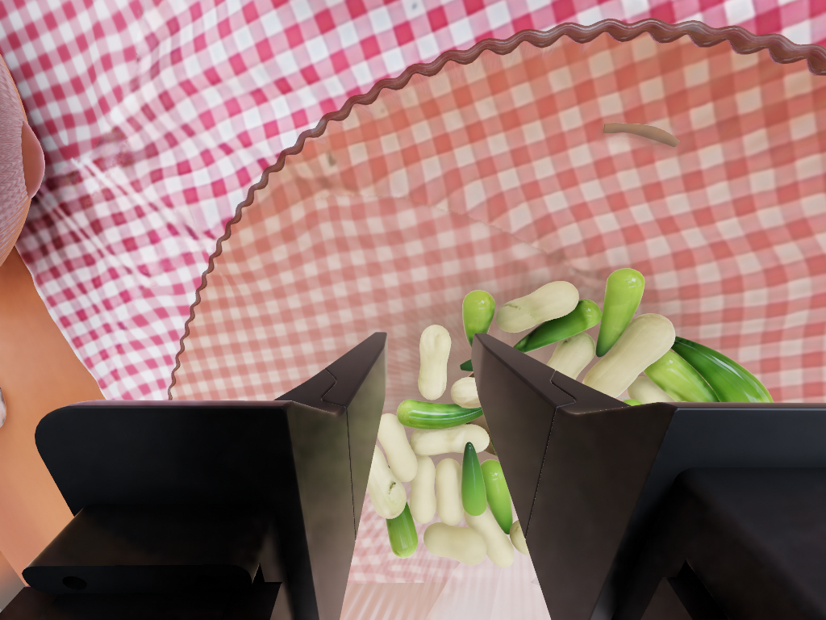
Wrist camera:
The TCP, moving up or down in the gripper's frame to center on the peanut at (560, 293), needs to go 1.0 centimetres up.
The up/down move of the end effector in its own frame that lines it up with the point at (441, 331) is 1.4 centimetres down.
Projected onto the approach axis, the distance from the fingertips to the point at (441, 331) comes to 4.0 centimetres.
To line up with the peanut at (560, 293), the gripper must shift right.
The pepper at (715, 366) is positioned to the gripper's right.
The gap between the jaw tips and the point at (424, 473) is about 10.0 centimetres.
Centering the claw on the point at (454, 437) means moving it 1.7 centimetres to the right and 7.3 centimetres down.
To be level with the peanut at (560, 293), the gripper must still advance 2.5 centimetres.
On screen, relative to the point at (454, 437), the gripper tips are higher.
